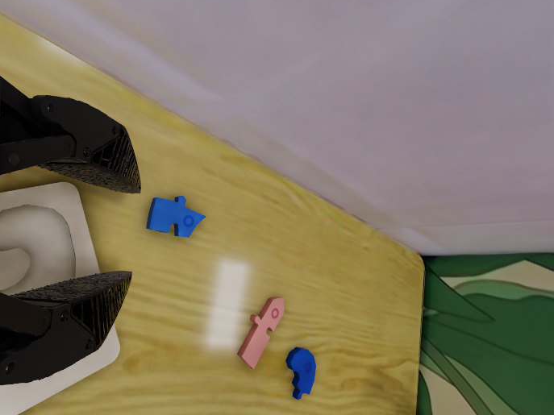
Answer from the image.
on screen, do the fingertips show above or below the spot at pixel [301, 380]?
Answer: The fingertips appear above the spot at pixel [301, 380] in the image.
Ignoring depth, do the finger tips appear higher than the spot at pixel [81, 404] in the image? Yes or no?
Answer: Yes.
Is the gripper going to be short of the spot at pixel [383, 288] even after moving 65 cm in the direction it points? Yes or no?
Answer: No.
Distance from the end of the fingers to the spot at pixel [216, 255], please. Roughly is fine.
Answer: About 4 in from the spot at pixel [216, 255].
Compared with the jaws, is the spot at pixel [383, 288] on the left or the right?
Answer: Right.
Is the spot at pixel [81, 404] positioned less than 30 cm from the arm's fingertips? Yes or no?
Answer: Yes.
